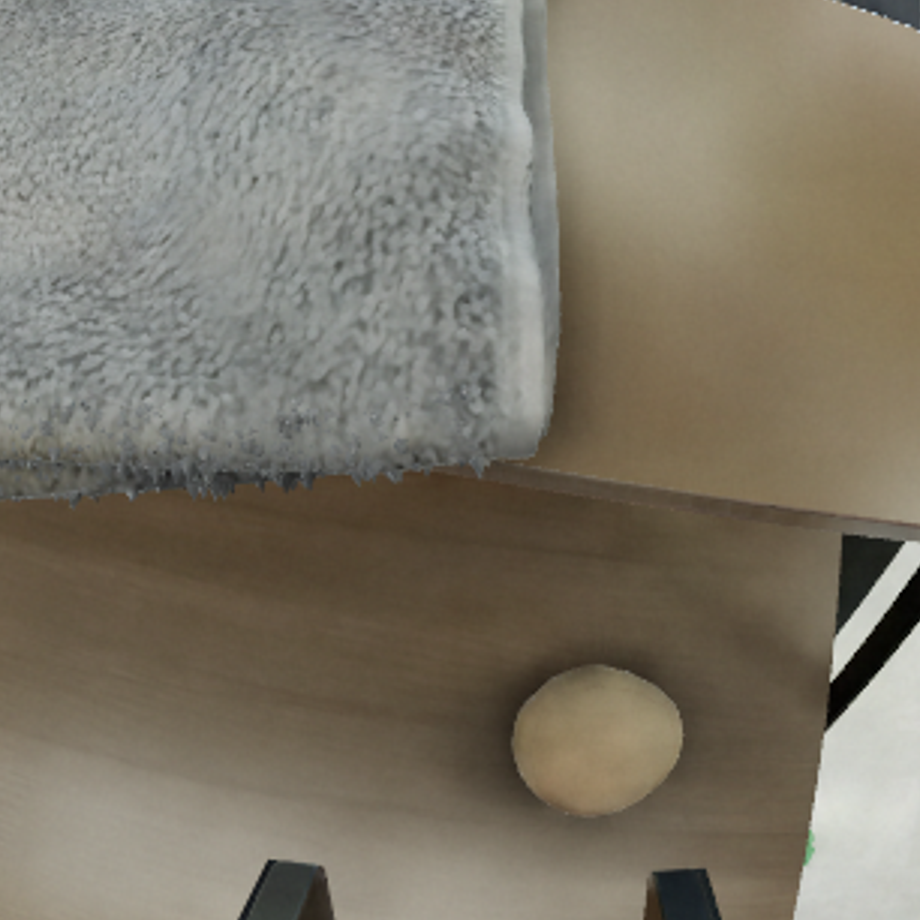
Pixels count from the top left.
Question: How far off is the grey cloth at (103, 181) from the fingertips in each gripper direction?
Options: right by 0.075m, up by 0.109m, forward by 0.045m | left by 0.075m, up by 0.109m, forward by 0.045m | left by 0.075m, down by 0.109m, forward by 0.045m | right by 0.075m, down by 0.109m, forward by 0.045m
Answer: left by 0.075m, up by 0.109m, forward by 0.045m

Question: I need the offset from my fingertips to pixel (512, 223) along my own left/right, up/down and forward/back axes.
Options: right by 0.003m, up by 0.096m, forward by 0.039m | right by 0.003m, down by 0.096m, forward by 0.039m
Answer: right by 0.003m, up by 0.096m, forward by 0.039m

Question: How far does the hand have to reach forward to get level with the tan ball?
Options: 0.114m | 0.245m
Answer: 0.114m

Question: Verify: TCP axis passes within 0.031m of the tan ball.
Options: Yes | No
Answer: No

